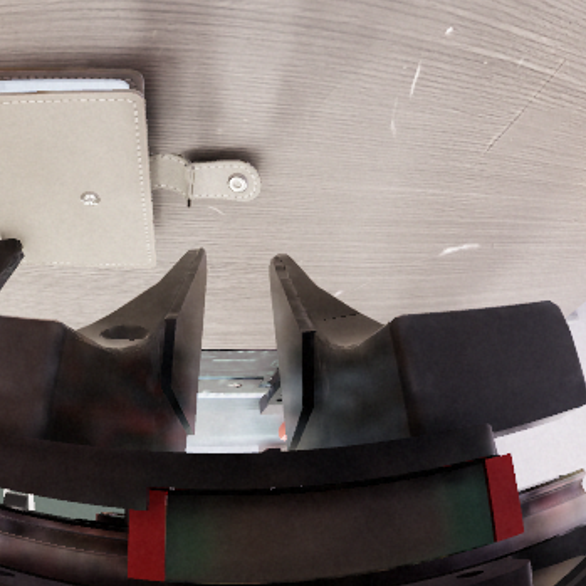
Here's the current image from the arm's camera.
- Verify: the grey card holder near <56, 143> has smaller depth from the camera than the surface at <403, 294>.
= yes
- Out of the surface at <261, 340> and the surface at <52, 94>, which one is the farther away?
= surface at <261, 340>
- Please identify which of the surface at <539, 10> and the surface at <434, 214> is nearest the camera.
= surface at <539, 10>
- Using depth, how far is the grey card holder near <56, 143> from the surface at <434, 214> (metres)? Leave out the unit.
= 0.20
